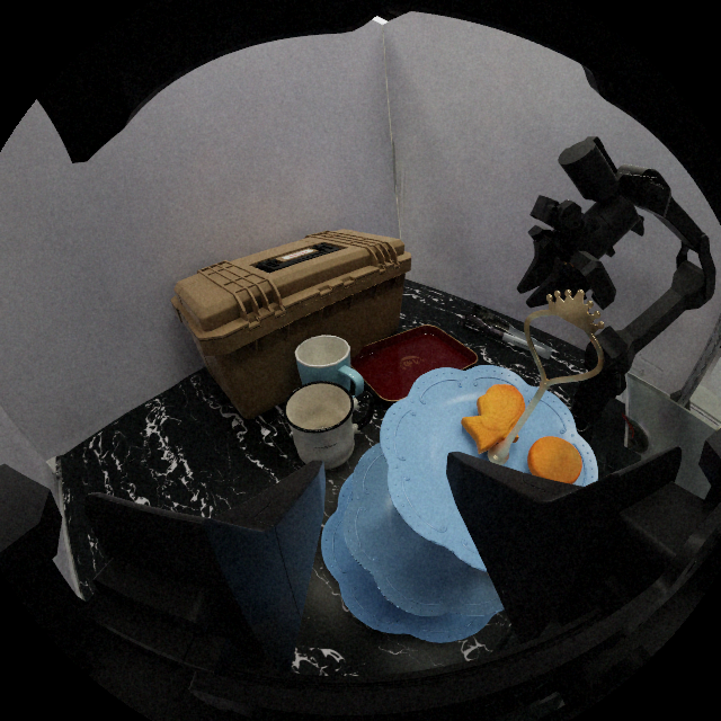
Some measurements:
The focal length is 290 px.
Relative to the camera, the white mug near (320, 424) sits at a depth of 0.44 metres.
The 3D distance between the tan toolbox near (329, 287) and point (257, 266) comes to 0.13 metres.
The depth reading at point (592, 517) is 0.03 metres.
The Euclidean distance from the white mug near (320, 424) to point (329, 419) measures 0.02 metres.
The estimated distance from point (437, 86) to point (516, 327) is 0.70 metres.
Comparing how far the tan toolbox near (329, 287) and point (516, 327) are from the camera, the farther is point (516, 327).
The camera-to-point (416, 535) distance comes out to 0.22 metres.
